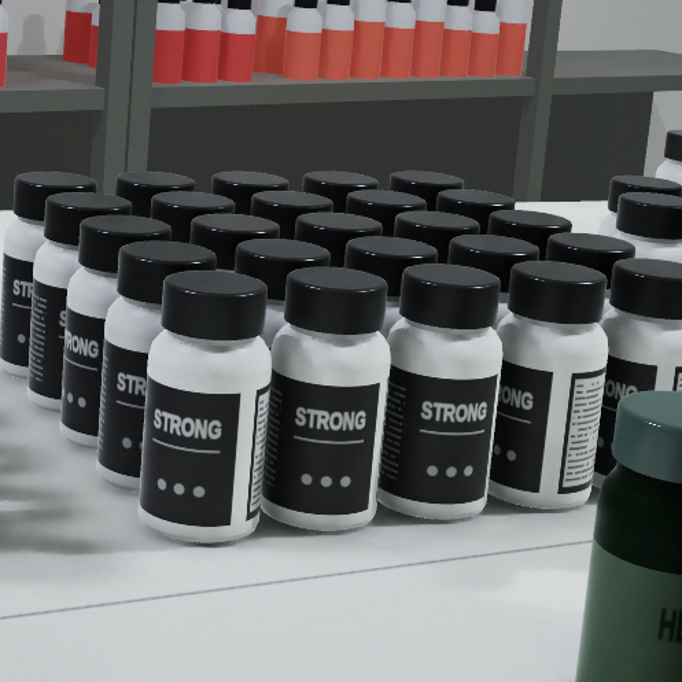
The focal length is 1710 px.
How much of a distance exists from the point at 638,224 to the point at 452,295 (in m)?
0.259

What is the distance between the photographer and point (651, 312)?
75.1cm

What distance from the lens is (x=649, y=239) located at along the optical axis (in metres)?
0.928

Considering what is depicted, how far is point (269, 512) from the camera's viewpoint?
27.71 inches

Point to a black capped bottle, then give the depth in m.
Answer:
(334, 404), 0.681 m

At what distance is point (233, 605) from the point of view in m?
0.622

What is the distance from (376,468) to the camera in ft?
2.310

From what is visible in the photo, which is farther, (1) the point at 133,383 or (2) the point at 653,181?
(2) the point at 653,181

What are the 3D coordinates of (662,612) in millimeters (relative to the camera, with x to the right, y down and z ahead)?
(99, 83, 540)

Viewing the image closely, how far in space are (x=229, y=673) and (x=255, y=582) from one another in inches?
2.97

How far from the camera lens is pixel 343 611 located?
0.627 meters

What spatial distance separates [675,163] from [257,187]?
435 mm

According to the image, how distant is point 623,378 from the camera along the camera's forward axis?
2.489 ft

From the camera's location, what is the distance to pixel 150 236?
2.438 ft

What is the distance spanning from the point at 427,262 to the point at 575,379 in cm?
8.1

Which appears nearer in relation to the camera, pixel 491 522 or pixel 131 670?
pixel 131 670

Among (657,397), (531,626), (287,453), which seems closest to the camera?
(657,397)

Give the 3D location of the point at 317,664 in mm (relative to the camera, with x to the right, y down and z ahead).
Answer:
(-8, 109, 584)
